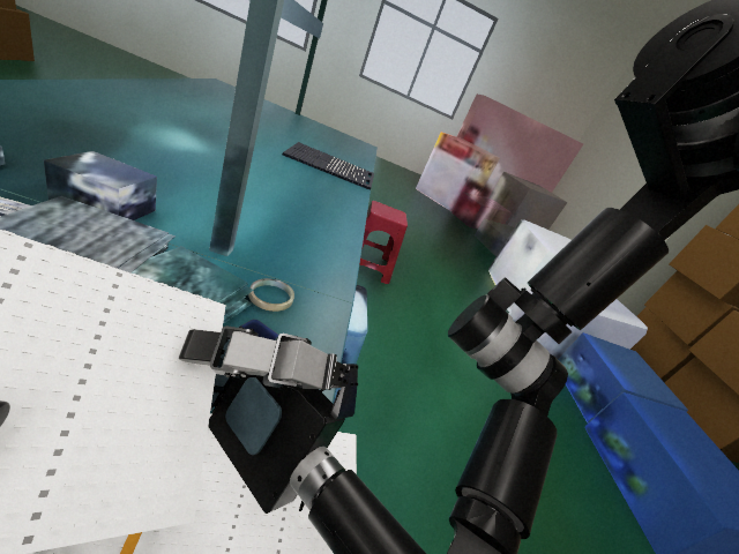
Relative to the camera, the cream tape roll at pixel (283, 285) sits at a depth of 72.9 centimeters.
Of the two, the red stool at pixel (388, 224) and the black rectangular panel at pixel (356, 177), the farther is the red stool.
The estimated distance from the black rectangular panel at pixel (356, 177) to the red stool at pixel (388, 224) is 65.0 centimeters.
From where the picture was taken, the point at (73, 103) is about 114.8 centimeters away.
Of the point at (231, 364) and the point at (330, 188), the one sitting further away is the point at (330, 188).
